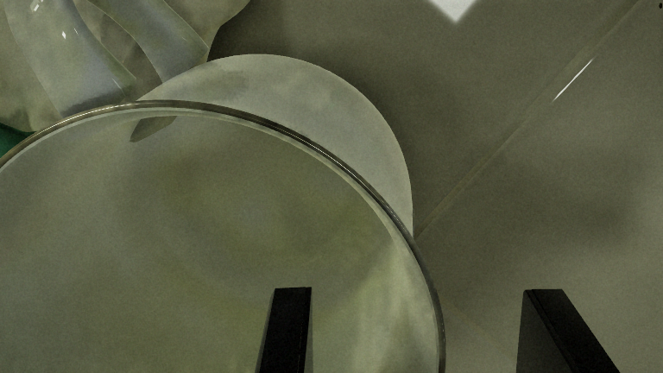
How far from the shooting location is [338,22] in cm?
20.6

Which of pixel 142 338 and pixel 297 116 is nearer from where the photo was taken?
pixel 297 116

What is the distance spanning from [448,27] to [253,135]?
64 mm

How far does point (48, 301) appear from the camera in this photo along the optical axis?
0.157 m

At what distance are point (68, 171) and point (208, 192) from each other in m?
0.072

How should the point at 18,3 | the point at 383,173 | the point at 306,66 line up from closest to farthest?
the point at 18,3
the point at 383,173
the point at 306,66

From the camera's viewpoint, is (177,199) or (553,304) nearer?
(553,304)

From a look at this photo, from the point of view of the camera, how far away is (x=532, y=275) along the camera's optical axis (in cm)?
22.5

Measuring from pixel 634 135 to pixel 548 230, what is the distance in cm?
3.7

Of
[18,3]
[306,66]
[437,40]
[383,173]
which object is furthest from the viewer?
[437,40]

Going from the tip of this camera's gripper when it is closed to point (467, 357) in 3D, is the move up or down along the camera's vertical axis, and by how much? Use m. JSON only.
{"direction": "down", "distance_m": 0.029}

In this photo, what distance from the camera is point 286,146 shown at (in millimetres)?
213

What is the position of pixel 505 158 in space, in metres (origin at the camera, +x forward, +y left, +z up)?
(0.214, -0.052, 0.008)

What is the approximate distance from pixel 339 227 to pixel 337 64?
0.049m

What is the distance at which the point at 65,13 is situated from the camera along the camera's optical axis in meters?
0.118

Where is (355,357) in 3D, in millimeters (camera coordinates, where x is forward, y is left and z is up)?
(172, -6, -41)

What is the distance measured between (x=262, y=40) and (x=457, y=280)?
0.313ft

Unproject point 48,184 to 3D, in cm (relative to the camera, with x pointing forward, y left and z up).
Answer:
(14.1, 5.5, 0.0)

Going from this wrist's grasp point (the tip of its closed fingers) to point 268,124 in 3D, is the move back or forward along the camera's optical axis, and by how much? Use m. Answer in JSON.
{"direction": "back", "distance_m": 0.024}

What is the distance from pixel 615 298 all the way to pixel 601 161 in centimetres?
4.5

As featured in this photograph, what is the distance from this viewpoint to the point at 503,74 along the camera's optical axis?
8.12 inches

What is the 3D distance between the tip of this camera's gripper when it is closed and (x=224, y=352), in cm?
7.6

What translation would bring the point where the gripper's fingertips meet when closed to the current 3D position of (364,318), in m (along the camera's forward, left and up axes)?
(0.051, 0.007, -0.007)

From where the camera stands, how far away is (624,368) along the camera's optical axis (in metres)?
0.233

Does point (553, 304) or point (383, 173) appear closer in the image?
point (553, 304)

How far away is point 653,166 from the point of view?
0.692 feet

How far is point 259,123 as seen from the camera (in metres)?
0.112
